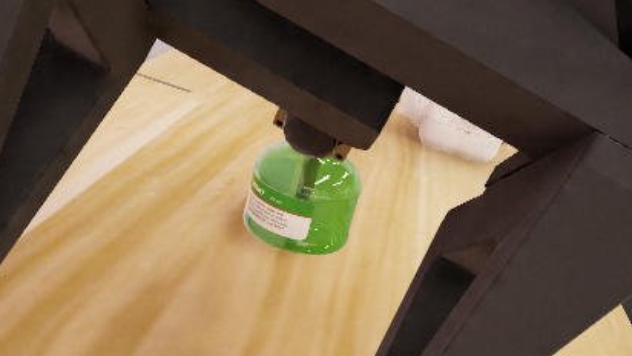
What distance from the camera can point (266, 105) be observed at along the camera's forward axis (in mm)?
485

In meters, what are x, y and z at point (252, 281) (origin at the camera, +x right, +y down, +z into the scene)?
(-0.024, 0.039, 0.265)

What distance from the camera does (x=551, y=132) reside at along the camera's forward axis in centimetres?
10.0

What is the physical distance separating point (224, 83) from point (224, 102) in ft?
0.15

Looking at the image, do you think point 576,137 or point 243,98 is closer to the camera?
point 576,137

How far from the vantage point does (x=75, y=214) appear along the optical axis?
0.28 meters

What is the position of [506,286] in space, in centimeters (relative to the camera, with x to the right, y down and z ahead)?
(2.6, 1.5, 9.5)

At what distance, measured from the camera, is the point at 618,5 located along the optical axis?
0.340 ft

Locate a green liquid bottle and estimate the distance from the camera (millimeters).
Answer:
(324, 198), 283 millimeters

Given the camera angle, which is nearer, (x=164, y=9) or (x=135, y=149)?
(x=164, y=9)

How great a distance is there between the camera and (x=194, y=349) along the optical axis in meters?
0.22

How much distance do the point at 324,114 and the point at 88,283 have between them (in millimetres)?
129

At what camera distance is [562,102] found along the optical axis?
0.09 meters

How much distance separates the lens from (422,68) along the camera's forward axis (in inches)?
4.06

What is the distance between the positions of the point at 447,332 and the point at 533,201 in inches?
0.88

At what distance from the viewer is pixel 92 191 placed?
0.30 m

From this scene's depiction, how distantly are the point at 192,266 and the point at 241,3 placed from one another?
0.14 metres

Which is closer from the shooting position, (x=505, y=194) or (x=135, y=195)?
(x=505, y=194)
